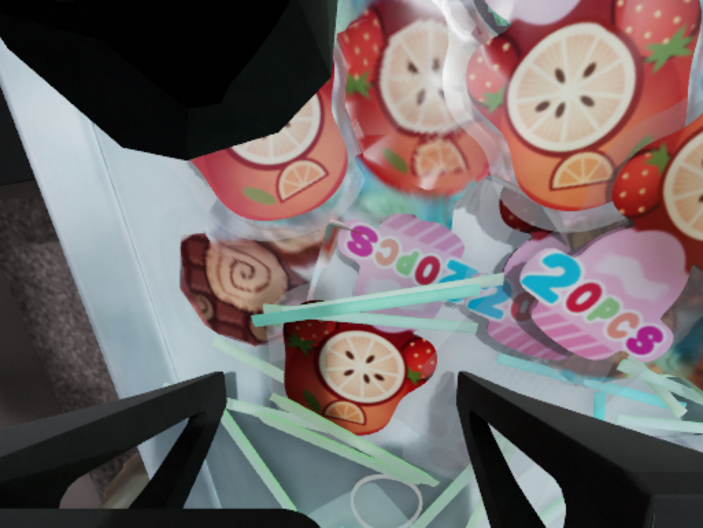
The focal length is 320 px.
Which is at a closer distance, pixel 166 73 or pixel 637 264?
pixel 166 73

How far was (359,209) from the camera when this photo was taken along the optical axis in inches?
4.21

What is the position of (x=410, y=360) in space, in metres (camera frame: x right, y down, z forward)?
(0.023, 0.037, 0.122)

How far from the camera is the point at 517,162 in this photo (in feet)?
0.289

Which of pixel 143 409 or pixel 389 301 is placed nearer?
pixel 143 409

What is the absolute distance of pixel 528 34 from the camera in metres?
0.081

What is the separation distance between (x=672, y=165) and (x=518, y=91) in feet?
0.150

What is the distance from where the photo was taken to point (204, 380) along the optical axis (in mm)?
107

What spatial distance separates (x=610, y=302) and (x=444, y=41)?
9.3cm

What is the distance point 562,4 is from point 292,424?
163 millimetres

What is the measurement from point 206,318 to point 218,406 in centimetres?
3.3

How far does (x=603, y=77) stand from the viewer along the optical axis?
83mm

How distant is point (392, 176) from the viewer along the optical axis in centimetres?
9.6

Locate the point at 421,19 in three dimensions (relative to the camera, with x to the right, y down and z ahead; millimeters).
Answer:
(20, -69, 88)

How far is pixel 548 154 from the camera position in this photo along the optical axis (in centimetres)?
8.7

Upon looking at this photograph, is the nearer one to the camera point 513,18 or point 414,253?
point 513,18

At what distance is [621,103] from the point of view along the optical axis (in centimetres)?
8.3

